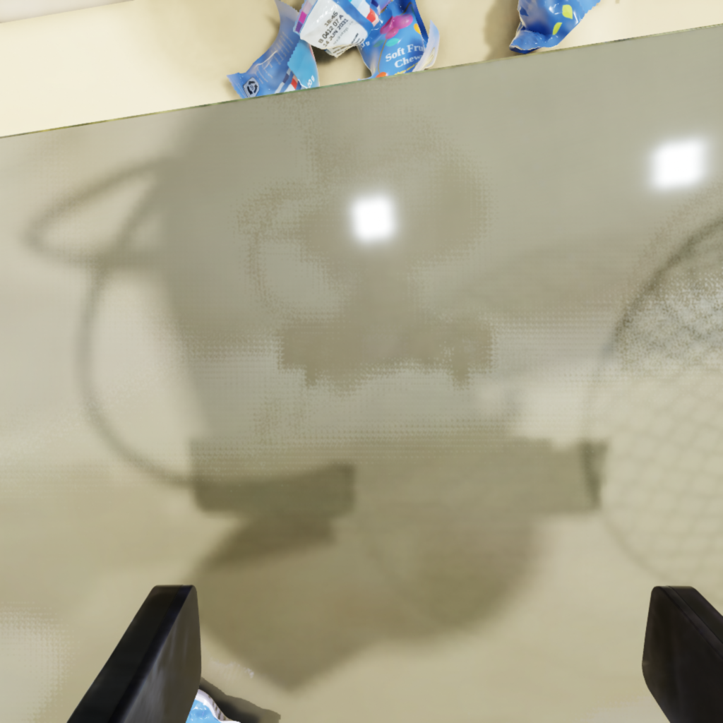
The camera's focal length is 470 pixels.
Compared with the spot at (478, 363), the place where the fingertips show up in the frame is lower.
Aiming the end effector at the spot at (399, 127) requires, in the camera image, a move up.
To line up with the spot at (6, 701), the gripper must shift left.
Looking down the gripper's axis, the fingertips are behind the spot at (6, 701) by 9.1 cm.
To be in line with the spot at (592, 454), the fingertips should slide 8.0 cm to the right.
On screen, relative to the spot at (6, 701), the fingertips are higher.
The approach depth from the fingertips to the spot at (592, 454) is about 8.3 cm.
